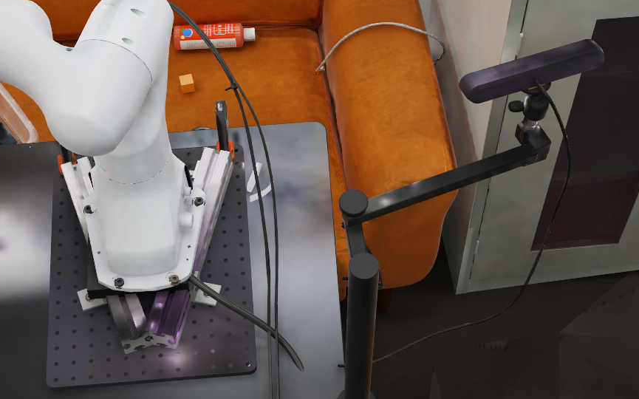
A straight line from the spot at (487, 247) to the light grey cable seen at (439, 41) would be 0.45 meters long.
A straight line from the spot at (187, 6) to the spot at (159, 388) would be 0.96 meters long.
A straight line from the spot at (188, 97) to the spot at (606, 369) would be 1.05 meters long.
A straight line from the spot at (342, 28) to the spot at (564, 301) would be 0.80 meters long.
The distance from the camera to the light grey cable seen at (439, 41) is 2.42 meters.
